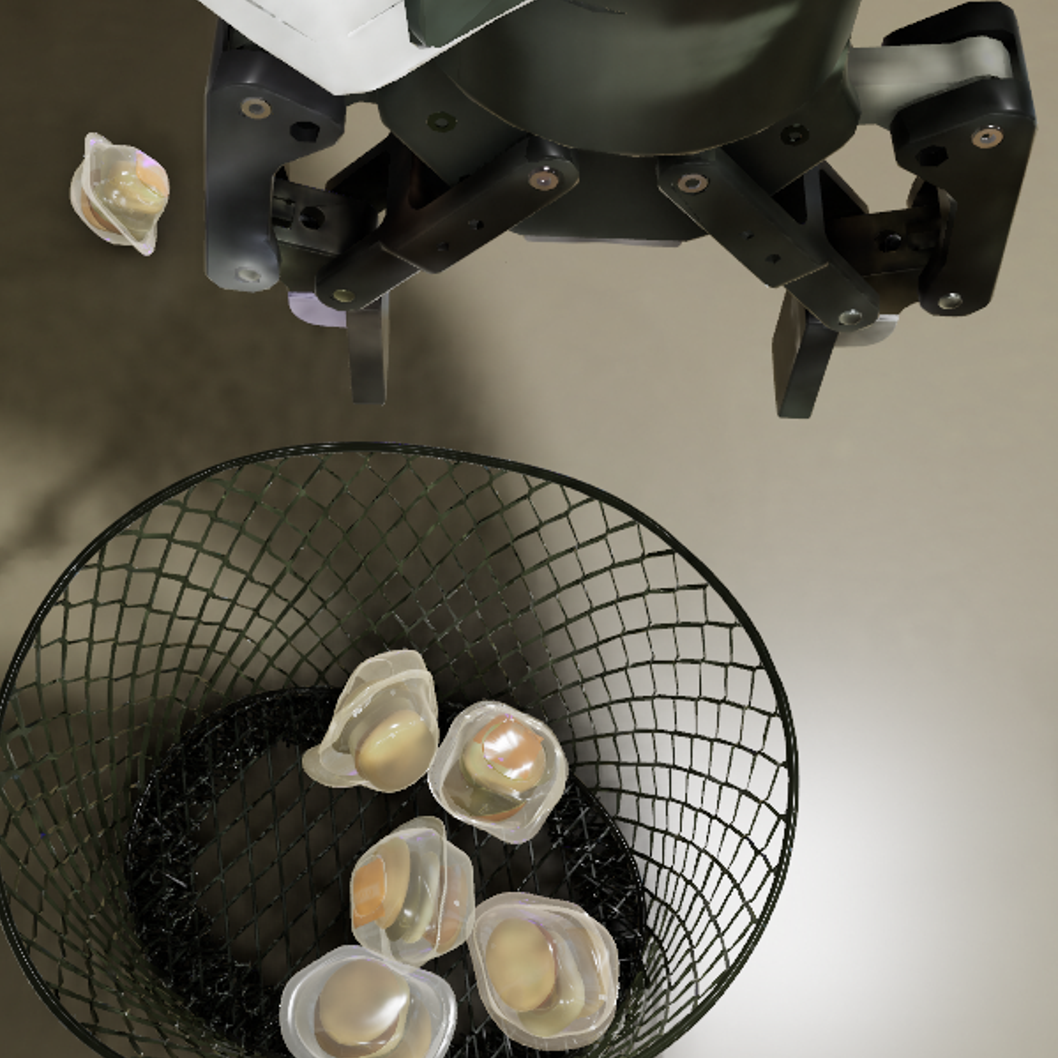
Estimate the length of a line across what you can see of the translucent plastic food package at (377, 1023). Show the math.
Actual size: about 4.9 cm
Endpoints: (284, 991), (448, 1048)
Size in pixels = sqrt((448 - 284)^2 + (1048 - 991)^2) = 174 px
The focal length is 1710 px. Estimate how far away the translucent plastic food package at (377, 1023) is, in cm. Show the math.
Depth = focal length * actual size / size in pixels = 1710 * 4.9 / 174 = 48.2 cm
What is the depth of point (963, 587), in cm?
57.8
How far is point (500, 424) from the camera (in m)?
0.603
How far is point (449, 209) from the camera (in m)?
0.306
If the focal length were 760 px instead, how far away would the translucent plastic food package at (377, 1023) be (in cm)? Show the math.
Depth = focal length * actual size / size in pixels = 760 * 4.9 / 174 = 21.4 cm
